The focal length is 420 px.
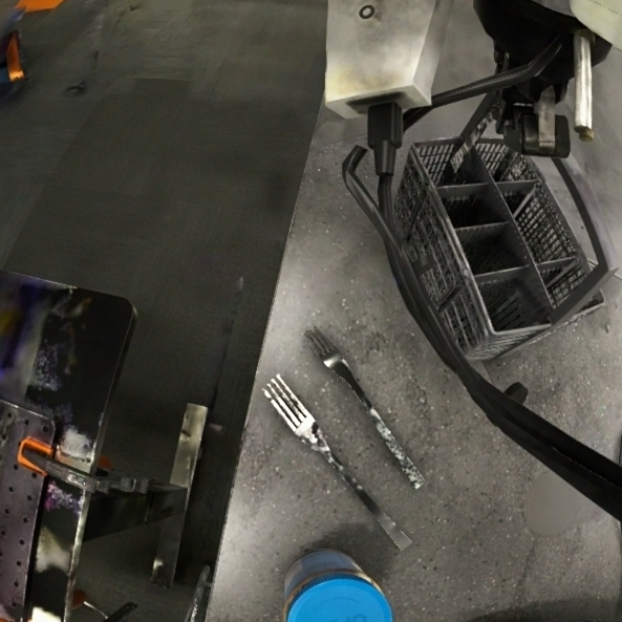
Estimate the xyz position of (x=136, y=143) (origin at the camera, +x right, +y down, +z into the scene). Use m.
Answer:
(-0.827, -0.789, 1.751)

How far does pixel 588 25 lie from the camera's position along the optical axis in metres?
0.095

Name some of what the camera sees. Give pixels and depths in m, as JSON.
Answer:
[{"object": "dark grey cutlery basket", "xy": [486, 212], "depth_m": 0.414}, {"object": "metal fork", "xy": [334, 364], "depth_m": 0.408}, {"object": "peanut butter jar", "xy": [338, 559], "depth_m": 0.303}]

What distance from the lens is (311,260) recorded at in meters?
0.472

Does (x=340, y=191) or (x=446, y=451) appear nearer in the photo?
(x=446, y=451)

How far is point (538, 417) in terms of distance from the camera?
9.2 cm

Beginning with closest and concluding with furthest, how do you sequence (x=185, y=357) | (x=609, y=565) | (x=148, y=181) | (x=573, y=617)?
(x=573, y=617) → (x=609, y=565) → (x=185, y=357) → (x=148, y=181)

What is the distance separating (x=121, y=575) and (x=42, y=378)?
1105mm

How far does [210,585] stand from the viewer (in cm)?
99.4

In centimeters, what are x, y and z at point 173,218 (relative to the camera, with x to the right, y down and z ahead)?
(-55.6, -37.0, 159.9)

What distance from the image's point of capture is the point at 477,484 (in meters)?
0.387

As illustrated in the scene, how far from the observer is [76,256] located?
1506mm

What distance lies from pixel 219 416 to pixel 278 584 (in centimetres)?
102.4

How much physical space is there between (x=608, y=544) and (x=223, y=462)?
1.128 metres

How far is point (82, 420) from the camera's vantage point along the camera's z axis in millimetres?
379

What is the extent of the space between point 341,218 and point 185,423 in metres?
0.948

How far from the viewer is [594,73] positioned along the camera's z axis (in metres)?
0.730

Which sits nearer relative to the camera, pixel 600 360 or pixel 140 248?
pixel 600 360
